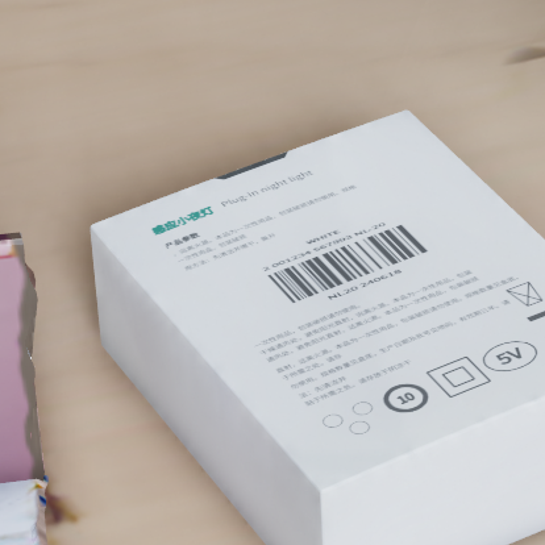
depth at the white carton box at [357, 307] (cm)	51.6
further back: the spot at [315, 28] or the spot at [207, 508]	spot at [315, 28]
the spot at [412, 238] camera range (cm)	52.9
lens-to-spot at [337, 215] distance (cm)	53.5
camera depth of the spot at [177, 315] (cm)	51.7
